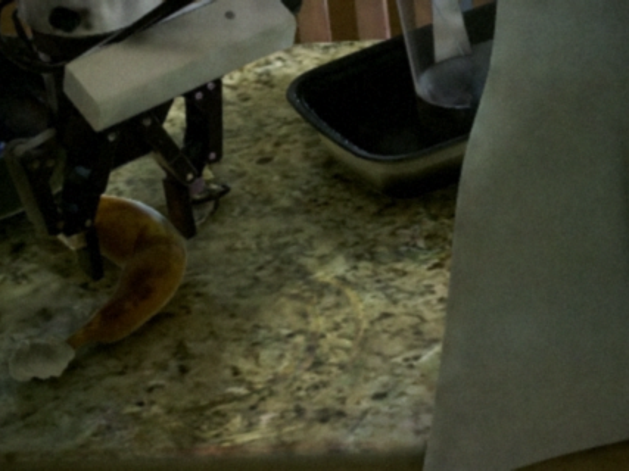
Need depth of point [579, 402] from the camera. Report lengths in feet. Approximately 5.1 ft.
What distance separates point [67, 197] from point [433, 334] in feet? Somewhere around 0.8 ft.
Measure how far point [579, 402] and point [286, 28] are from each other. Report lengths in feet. It comes to 0.9 ft.
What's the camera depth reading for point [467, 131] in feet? The camera is 6.1 ft from point [467, 131].
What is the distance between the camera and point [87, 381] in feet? 5.5 ft.
